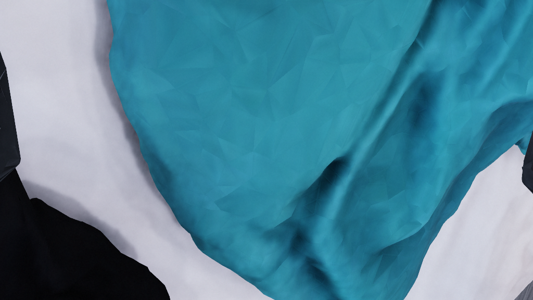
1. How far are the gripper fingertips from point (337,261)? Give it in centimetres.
13.7 cm away.
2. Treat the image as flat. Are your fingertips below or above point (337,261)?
In the image, the fingertips are above point (337,261).
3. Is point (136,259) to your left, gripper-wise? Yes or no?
yes
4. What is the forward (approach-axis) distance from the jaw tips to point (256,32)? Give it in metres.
About 0.060 m along the axis.
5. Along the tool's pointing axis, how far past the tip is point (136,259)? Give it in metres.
Approx. 0.074 m.
